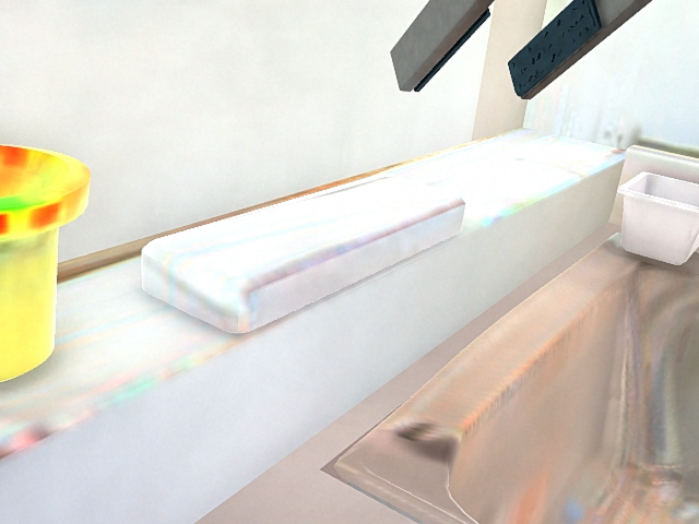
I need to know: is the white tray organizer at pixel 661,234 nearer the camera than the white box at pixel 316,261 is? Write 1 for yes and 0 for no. 0
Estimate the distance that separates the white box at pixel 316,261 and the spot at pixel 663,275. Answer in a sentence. The spot at pixel 663,275 lies at a distance from the white box at pixel 316,261 of about 342 mm.
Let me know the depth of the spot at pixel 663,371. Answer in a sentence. The depth of the spot at pixel 663,371 is 548 mm.
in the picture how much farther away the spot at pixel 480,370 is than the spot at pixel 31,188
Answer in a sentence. Compared with the spot at pixel 31,188, the spot at pixel 480,370 is farther from the lens by 142 mm.
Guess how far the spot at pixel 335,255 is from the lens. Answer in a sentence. The spot at pixel 335,255 is at a depth of 288 mm.
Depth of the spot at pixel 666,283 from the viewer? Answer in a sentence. From the lens, the spot at pixel 666,283 is about 528 mm away.
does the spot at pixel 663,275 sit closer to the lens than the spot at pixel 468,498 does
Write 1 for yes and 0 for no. 0
